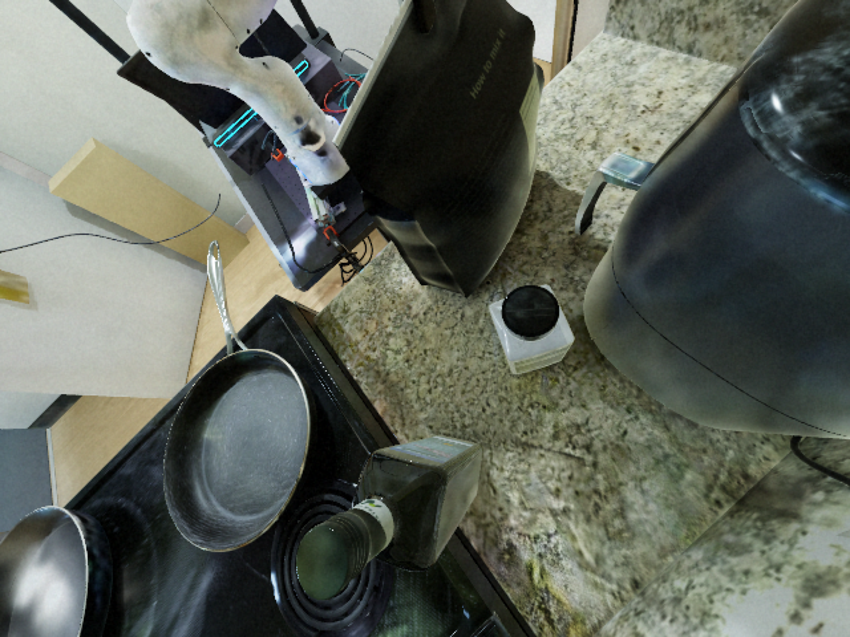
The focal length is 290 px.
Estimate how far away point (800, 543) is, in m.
0.24
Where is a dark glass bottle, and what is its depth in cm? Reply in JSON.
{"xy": [430, 477], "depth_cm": 22.3}
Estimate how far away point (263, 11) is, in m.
0.49
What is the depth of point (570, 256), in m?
0.46
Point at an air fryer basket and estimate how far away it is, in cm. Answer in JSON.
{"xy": [620, 171], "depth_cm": 30.7}
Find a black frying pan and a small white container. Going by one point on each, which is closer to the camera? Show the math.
Black frying pan: at (262, 451), depth ≈ 45.7 cm
Small white container: at (526, 345), depth ≈ 31.5 cm
Depths: 31.5 < 45.7
Closer: small white container
